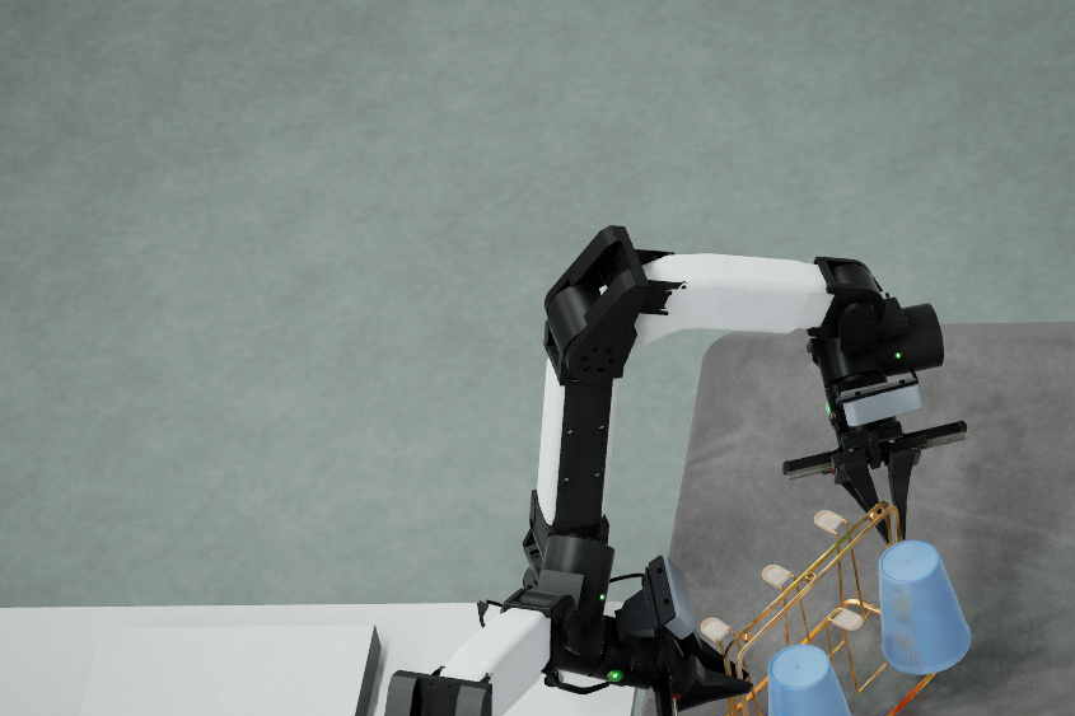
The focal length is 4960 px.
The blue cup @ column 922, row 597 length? I make the blue cup @ column 922, row 597 about 0.13 m.
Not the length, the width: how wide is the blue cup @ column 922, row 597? That'd be about 0.07 m.
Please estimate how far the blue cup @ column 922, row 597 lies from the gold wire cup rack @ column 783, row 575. Straight line: 0.13 m.
